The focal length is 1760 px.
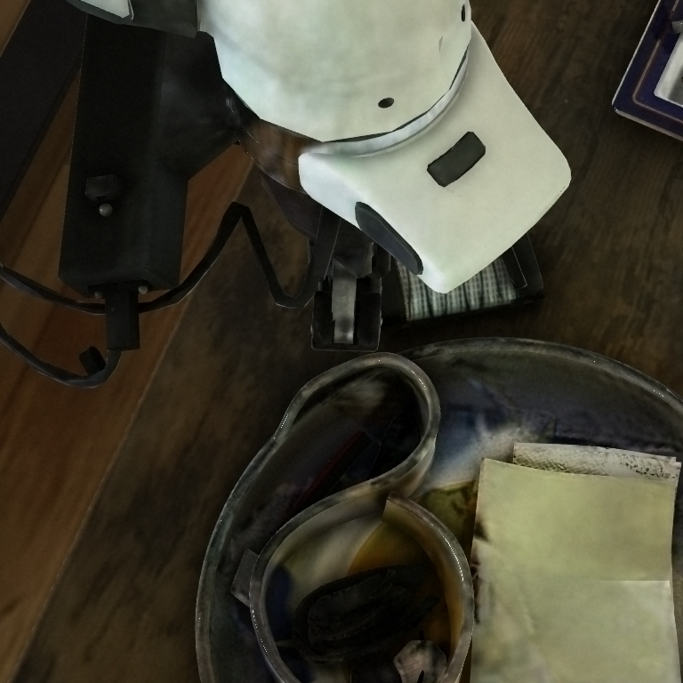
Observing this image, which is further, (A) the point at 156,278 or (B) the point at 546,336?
(B) the point at 546,336

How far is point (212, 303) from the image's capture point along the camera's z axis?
90.5 cm

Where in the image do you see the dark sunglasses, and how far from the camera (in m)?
[373,633], 0.827 m

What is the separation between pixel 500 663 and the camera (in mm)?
823

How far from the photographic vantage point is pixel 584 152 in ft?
3.084

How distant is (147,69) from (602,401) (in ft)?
1.046

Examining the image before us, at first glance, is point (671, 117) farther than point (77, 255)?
Yes

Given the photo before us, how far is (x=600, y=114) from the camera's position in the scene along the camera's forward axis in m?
0.948

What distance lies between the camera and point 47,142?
1778 mm

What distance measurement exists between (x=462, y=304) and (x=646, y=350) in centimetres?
9.9

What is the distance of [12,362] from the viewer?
169.3 cm

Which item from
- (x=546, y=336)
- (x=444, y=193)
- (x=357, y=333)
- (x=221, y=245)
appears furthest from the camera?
(x=546, y=336)

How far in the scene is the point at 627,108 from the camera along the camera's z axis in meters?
0.920

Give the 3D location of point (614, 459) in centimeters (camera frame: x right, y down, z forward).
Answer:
(13.3, 5.7, 85.6)

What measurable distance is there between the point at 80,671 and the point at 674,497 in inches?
11.65

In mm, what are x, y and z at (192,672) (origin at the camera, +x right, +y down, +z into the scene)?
(-71, 158, 836)

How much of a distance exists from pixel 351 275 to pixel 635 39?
1.114 ft

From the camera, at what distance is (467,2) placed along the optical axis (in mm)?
589
